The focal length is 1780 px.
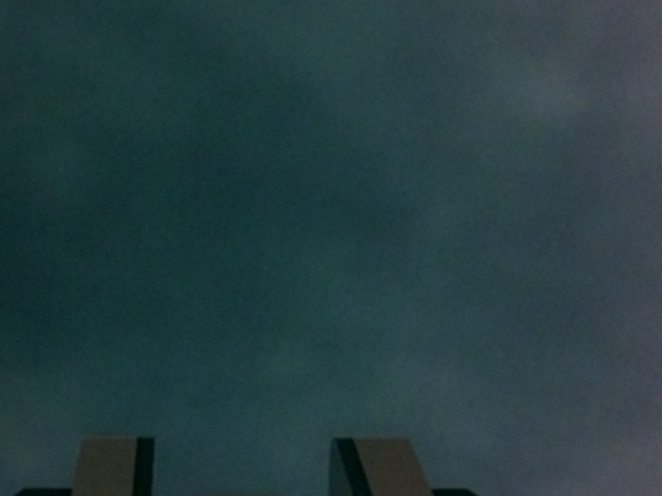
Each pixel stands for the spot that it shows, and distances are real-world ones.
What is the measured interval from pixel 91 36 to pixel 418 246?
0.05 m

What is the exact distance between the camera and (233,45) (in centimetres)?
20.9

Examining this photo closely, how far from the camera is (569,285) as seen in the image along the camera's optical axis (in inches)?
8.68

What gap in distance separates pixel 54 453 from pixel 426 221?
5.4 cm

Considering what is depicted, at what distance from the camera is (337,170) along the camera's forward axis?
0.702 feet

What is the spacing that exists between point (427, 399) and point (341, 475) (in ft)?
0.22

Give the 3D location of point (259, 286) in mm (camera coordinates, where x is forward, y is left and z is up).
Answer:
(217, 9, -5)

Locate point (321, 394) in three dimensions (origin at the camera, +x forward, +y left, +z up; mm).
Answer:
(221, 1, -18)

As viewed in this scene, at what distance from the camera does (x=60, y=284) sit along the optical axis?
8.42 inches

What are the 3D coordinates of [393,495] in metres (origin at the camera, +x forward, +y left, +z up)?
(0.147, -0.005, -0.020)

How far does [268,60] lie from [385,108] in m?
0.01

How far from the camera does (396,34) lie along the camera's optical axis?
211 mm

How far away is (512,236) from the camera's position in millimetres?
218

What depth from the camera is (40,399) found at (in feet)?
0.71

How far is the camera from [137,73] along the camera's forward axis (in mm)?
209

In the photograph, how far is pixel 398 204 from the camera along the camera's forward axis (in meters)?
0.22
